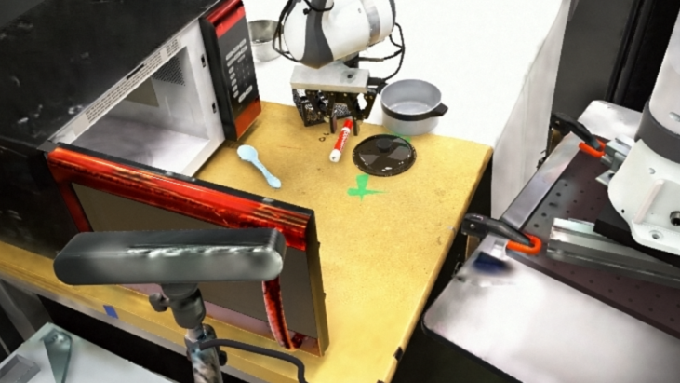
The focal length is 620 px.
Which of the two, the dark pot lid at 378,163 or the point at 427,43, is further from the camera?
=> I think the point at 427,43.
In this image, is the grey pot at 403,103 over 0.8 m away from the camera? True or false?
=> true
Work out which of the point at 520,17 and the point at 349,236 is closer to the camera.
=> The point at 349,236, I think.
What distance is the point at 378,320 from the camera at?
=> The camera is 0.93 m from the point at 378,320.
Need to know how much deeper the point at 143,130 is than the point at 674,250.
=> Approximately 0.48 m.
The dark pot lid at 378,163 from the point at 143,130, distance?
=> Around 0.47 m.
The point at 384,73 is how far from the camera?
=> It's about 1.42 m away.
